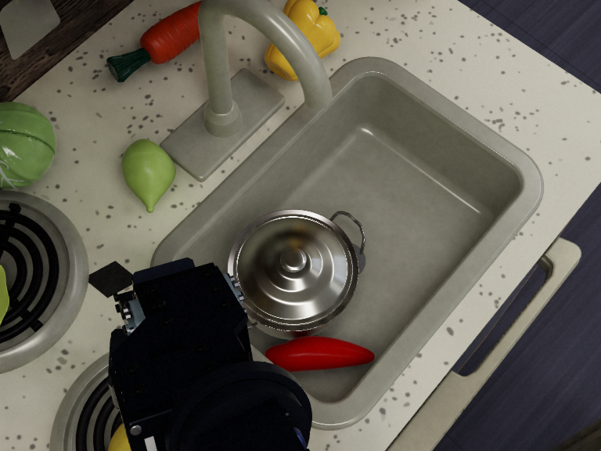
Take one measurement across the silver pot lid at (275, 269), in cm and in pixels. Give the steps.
Physical span ~ 8.9 cm
Edges: (233, 269), (352, 269)
Span in the image = 352 - 233 = 119 px
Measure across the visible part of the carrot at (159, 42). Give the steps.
Physical span ~ 2.9 cm
Edges: (150, 27), (171, 60)
Span in the image = sqrt((171 - 150)**2 + (60 - 27)**2) = 39 px
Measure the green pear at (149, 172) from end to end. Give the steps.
Physical span ~ 4.4 cm
Edges: (129, 146), (165, 192)
Span in the image = sqrt((165 - 129)**2 + (192 - 146)**2) = 58 px
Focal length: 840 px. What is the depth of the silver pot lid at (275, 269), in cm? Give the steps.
Distance = focal length * physical span / span in the image = 840 * 8.9 / 119 = 62.8 cm
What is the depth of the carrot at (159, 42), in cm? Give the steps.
Distance = focal length * physical span / span in the image = 840 * 2.9 / 39 = 62.5 cm
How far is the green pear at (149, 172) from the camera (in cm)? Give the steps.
Distance = focal length * physical span / span in the image = 840 * 4.4 / 58 = 63.7 cm
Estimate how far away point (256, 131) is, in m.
0.653
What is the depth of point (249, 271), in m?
0.618
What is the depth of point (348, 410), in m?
0.557
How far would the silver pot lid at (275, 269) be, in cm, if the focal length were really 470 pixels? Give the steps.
Distance = focal length * physical span / span in the image = 470 * 8.9 / 119 = 35.2 cm
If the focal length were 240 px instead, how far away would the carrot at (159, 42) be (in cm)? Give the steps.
Distance = focal length * physical span / span in the image = 240 * 2.9 / 39 = 17.8 cm
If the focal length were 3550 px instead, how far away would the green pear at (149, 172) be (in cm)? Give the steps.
Distance = focal length * physical span / span in the image = 3550 * 4.4 / 58 = 269.3 cm
